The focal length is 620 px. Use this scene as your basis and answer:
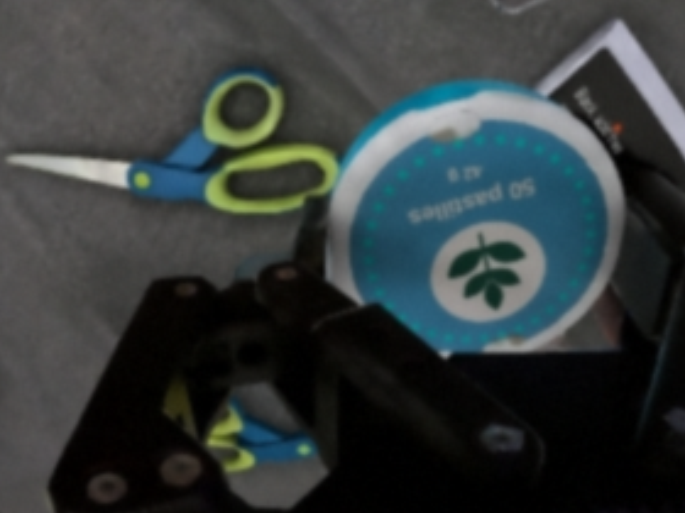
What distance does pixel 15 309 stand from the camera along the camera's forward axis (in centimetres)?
40.0

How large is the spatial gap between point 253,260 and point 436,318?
55 mm

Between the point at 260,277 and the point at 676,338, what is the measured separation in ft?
0.244

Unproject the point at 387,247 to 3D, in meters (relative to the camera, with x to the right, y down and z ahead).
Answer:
(0.011, -0.002, 0.152)

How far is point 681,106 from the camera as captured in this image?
13.14 inches

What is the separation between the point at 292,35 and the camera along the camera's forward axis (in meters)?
0.309

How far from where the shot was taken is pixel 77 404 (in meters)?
0.443

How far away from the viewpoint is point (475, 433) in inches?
2.96

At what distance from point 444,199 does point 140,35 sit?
0.241m

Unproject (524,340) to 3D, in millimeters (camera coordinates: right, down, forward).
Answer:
(50, 24, 166)

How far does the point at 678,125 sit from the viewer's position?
324mm

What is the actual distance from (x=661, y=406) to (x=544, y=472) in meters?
0.019

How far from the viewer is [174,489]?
7.2 cm

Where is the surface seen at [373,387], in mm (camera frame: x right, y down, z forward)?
(4, 19, 87)

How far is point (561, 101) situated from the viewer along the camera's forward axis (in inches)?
12.45

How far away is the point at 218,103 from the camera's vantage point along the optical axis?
327 millimetres
